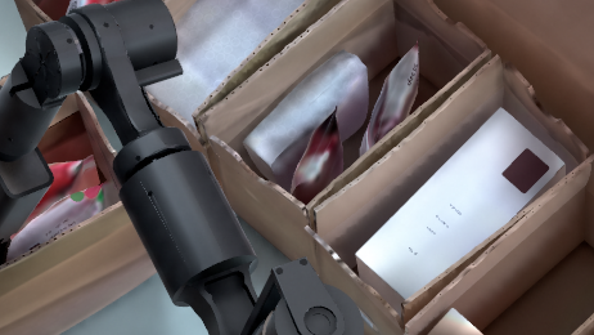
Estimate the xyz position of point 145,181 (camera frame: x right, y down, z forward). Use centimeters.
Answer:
(-11.2, 1.0, 278.1)

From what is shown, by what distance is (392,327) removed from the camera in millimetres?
3063

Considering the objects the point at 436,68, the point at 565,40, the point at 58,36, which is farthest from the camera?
the point at 436,68

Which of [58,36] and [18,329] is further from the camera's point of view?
[18,329]

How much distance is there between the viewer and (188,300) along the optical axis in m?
2.78

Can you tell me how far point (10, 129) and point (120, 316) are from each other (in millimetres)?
359

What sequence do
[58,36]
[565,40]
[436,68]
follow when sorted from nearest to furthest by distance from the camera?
1. [58,36]
2. [565,40]
3. [436,68]

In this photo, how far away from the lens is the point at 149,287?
3.22m

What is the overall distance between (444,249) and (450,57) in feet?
0.61

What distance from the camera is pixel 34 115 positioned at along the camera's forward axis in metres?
2.87

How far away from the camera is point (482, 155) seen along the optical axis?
121.37 inches

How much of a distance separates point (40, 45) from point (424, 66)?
19.83 inches

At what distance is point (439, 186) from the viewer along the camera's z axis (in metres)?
3.08

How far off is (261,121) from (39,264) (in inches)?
8.82

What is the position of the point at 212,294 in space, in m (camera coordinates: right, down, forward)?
(-0.062, 0.094, 2.771)

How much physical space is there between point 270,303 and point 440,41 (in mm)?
515

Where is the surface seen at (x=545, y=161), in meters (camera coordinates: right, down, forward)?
(0.205, -0.005, 3.076)

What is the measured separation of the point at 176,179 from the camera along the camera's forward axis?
2777 millimetres

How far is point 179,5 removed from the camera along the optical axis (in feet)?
10.29

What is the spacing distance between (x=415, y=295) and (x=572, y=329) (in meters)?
0.23

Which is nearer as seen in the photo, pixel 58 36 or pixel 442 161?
pixel 58 36

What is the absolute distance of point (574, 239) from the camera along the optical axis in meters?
3.17
